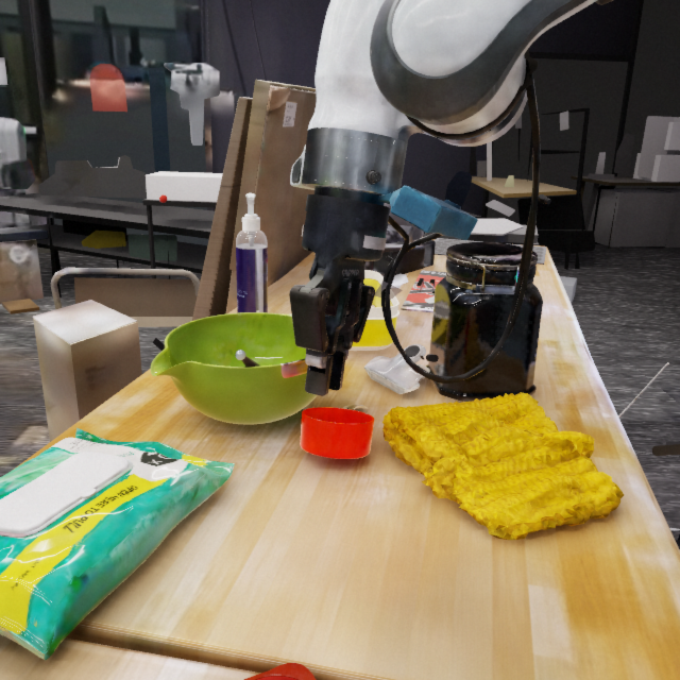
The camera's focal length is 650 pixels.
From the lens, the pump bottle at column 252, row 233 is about 97.4 cm away.
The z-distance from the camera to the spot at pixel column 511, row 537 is 53.5 cm.
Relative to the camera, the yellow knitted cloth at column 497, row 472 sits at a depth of 59.9 cm.
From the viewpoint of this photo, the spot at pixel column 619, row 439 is 70.9 cm away.
